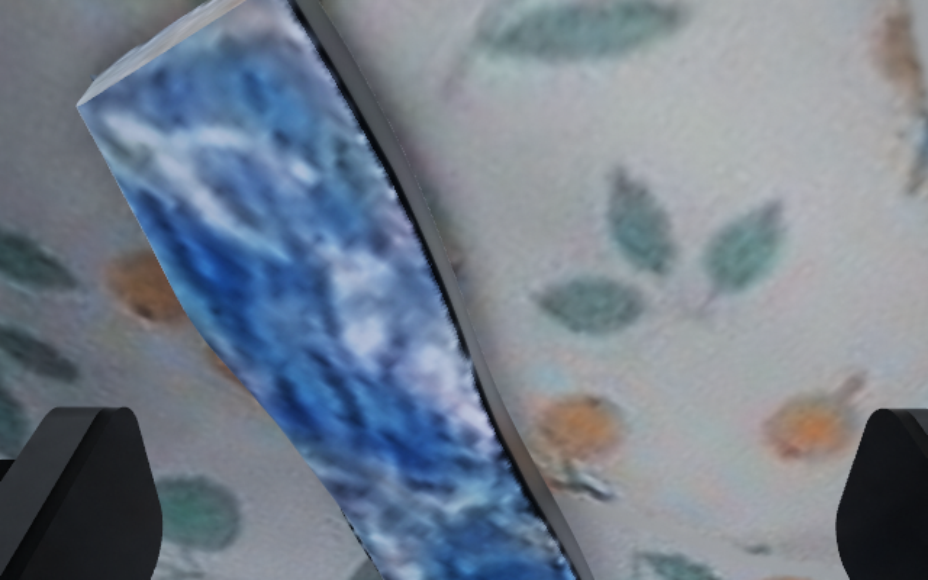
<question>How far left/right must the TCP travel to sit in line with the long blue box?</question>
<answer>Left by 2.9 cm.</answer>
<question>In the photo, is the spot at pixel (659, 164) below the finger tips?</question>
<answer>No.</answer>
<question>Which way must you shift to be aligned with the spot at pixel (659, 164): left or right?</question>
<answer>Right.</answer>
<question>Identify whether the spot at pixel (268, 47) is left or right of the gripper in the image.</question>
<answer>Left.</answer>
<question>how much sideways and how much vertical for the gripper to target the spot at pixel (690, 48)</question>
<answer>Right by 4.2 cm / up by 1.9 cm.</answer>
